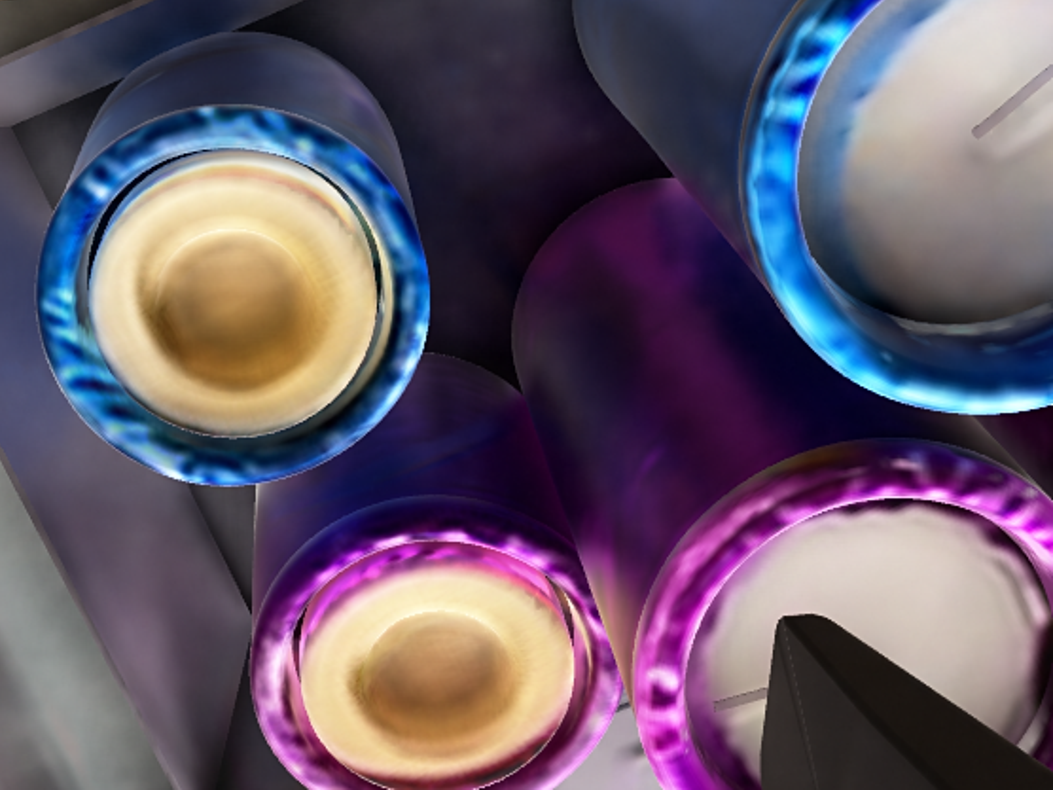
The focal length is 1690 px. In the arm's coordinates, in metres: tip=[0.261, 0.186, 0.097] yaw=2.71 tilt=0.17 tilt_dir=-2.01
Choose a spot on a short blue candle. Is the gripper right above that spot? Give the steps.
Short blue candle: at (177, 340)
Spot straight below the gripper: (327, 232)
Gap right in the picture ≈ -0.020 m
Gap up in the picture ≈ -0.016 m
Picture right, in the arm's axes = (cos(yaw), sin(yaw)) = (cos(2.71), sin(2.71)) = (-0.908, 0.418)
Picture up, in the arm's axes = (-sin(yaw), cos(yaw)) = (-0.418, -0.908)
Move = gap right × picture right + gap up × picture up = -0.020 × (-0.908, 0.418) + (-0.016) × (-0.418, -0.908) = (0.025, 0.006) m
Goal = tip + move = (0.261, 0.186) + (0.025, 0.006) = (0.286, 0.192) m
Length of the move = √(0.025² + 0.006²) = 0.026 m
Lined up (within 0.02 m)? 0.026 ≥ 0.02, so no
